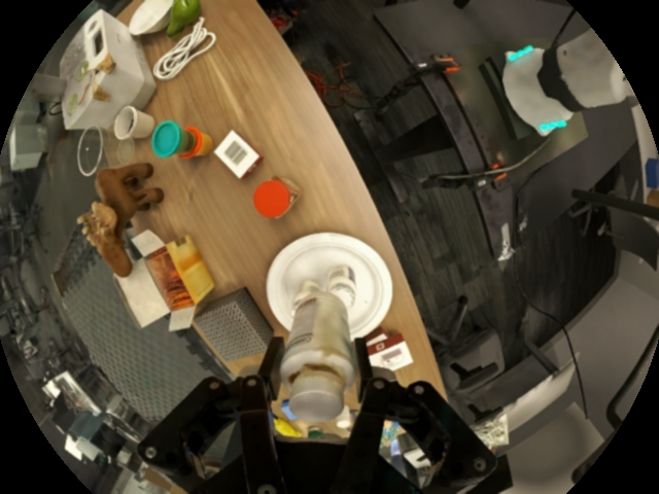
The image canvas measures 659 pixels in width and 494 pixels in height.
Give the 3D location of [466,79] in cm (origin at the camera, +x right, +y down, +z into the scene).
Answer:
(26.4, -32.1, 31.8)

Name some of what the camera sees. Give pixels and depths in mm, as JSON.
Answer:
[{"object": "white bottle", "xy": [321, 328], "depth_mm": 130}, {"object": "white planter appliance", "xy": [135, 72], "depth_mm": 228}, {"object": "green avocado", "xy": [173, 33], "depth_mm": 249}, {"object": "open yellow box", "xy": [179, 250], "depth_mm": 340}, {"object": "office chair", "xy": [469, 373], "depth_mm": 960}]

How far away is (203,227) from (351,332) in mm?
337

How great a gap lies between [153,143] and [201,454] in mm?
343

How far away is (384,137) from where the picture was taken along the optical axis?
129.6 centimetres

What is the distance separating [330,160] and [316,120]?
6.8 cm

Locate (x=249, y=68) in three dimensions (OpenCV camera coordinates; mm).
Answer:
(-136, -304, 304)

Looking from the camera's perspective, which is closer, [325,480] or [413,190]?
[325,480]

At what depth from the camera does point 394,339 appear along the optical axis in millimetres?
406

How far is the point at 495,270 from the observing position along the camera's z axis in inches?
60.71

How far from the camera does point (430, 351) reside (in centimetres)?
46.2

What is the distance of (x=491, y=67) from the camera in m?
0.283

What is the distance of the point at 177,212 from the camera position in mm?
376

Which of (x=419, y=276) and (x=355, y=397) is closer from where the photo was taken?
(x=355, y=397)

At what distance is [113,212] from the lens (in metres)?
0.241

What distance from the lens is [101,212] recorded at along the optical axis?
22.3cm

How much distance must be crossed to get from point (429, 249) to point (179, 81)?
61.72 inches

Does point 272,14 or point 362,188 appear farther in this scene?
point 272,14
